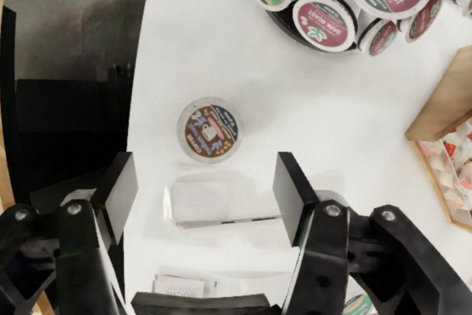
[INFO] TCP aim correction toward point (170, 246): left: 35 mm and down: 140 mm
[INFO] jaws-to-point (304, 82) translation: right: 95 mm, up: 9 mm and forward: 132 mm
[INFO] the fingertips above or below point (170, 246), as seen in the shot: above
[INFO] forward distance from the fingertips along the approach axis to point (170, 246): 69 mm
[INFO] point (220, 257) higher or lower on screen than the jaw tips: lower
